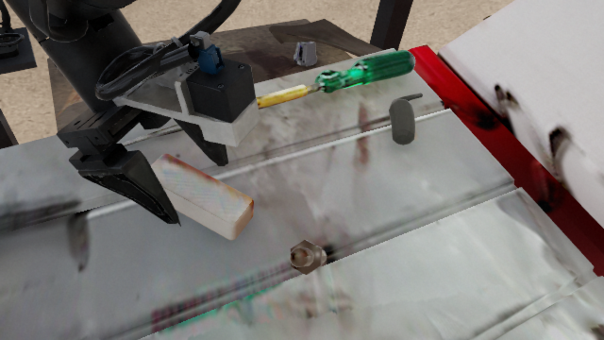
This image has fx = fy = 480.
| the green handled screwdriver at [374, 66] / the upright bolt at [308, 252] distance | 0.28 m |
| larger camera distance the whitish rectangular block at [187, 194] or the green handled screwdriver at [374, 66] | the green handled screwdriver |
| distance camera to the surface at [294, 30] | 0.67 m |
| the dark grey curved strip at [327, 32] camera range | 0.68 m |
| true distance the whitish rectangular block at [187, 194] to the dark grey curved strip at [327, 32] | 0.38 m |
